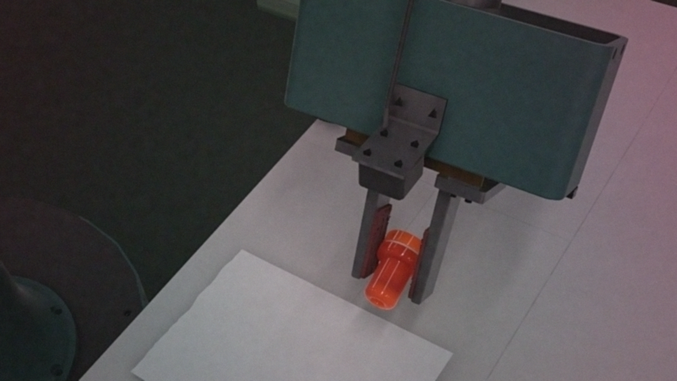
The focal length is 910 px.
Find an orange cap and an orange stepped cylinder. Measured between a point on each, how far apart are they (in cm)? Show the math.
Orange cap: at (403, 235), depth ≈ 47.9 cm
Orange stepped cylinder: at (400, 254), depth ≈ 47.4 cm
Offset across the image ≈ 1.0 cm
Depth offset = 47.9 - 47.4 = 0.5 cm
Distance = sqrt(offset across the image^2 + depth offset^2) = sqrt(1.0^2 + 0.5^2) = 1.1 cm
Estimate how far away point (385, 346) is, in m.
0.512
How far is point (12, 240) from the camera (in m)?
1.199
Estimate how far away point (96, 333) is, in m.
1.089
